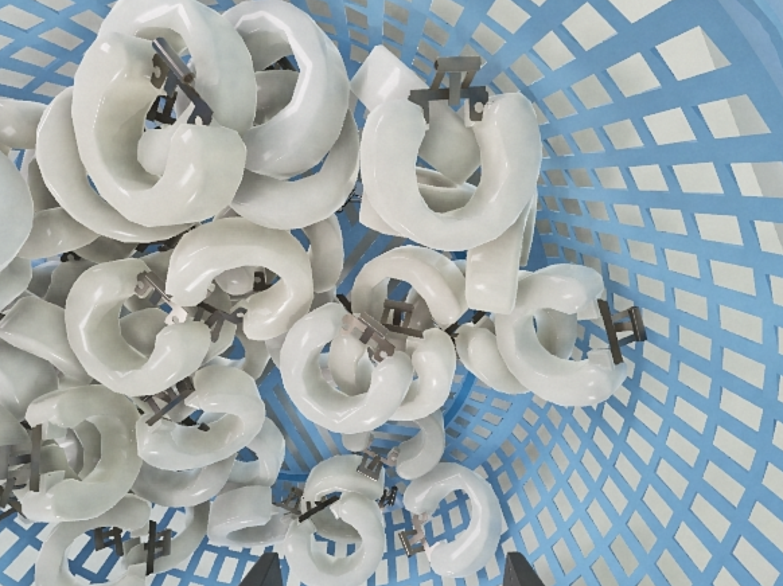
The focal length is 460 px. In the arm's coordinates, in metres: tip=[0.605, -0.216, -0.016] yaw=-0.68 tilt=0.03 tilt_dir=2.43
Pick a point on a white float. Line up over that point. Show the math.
White float: at (416, 460)
Going straight down, the gripper lands at: (399, 418)
Offset right in the picture ≈ 0.006 m
Offset up in the picture ≈ -0.034 m
Picture right, in the arm's axes = (cos(yaw), sin(yaw)) = (cos(-0.68), sin(-0.68)) = (0.778, -0.629)
Picture up, in the arm's axes = (-sin(yaw), cos(yaw)) = (0.629, 0.778)
Move = offset right * picture right + offset up * picture up = 0.006 * (0.778, -0.629) + (-0.034) * (0.629, 0.778) = (-0.017, -0.030) m
Target = tip + move = (0.605, -0.216) + (-0.017, -0.030) = (0.588, -0.246) m
Length of the move = sqrt((-0.017)^2 + (-0.030)^2) = 0.034 m
Lined up before the move (within 0.02 m)? 0.034 >= 0.02, so no
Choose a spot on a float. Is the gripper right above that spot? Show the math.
Float: at (459, 554)
Going straight down, the gripper lands at: (399, 418)
Offset right in the picture ≈ 0.022 m
Offset up in the picture ≈ -0.056 m
Picture right, in the arm's axes = (cos(yaw), sin(yaw)) = (cos(-0.68), sin(-0.68)) = (0.778, -0.629)
Picture up, in the arm's axes = (-sin(yaw), cos(yaw)) = (0.629, 0.778)
Move = offset right * picture right + offset up * picture up = 0.022 * (0.778, -0.629) + (-0.056) * (0.629, 0.778) = (-0.018, -0.057) m
Target = tip + move = (0.605, -0.216) + (-0.018, -0.057) = (0.587, -0.273) m
Length of the move = sqrt((-0.018)^2 + (-0.057)^2) = 0.060 m
Lined up (within 0.02 m)? 0.060 >= 0.02, so no
